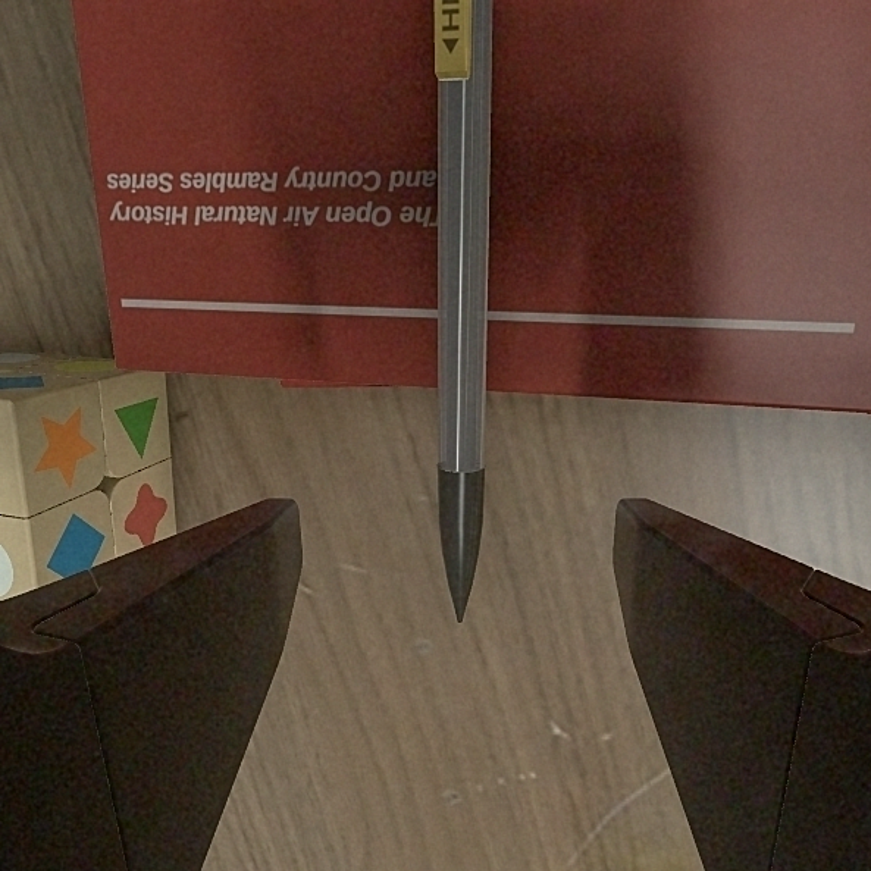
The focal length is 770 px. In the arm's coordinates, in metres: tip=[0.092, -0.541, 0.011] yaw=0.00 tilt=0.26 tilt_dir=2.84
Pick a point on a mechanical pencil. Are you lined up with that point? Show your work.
Mechanical pencil: at (459, 265)
Going straight down, the gripper lands at: (538, 426)
Error right in the picture ≈ -0.007 m
Error up in the picture ≈ 0.037 m
Picture right, in the arm's axes = (cos(yaw), sin(yaw)) = (cos(0.00), sin(0.00)) = (1.000, 0.000)
Picture up, in the arm's axes = (-sin(yaw), cos(yaw)) = (0.000, 1.000)
Move = error right × picture right + error up × picture up = -0.007 × (1.000, 0.000) + 0.037 × (0.000, 1.000) = (-0.007, 0.037) m
New position = tip + move = (0.092, -0.541) + (-0.007, 0.037) = (0.085, -0.504) m
Length of the move = √((-0.007)² + 0.037²) = 0.038 m
Lined up (within 0.02 m)? 0.038 ≥ 0.02, so no
